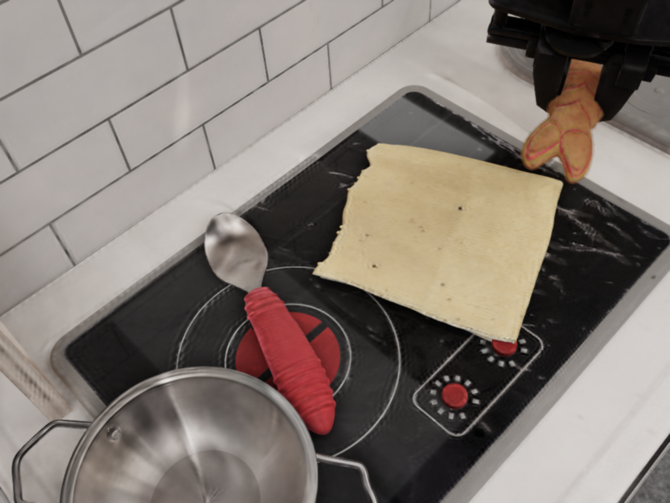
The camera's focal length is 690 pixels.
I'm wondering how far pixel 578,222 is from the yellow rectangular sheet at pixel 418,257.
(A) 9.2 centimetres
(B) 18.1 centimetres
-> A
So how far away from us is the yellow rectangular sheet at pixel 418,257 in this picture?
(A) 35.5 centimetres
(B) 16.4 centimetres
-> A
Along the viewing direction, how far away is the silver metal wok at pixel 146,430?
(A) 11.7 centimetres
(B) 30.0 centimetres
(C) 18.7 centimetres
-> B
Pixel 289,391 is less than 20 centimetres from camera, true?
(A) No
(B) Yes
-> A
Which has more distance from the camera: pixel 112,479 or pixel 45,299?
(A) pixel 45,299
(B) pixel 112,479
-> A
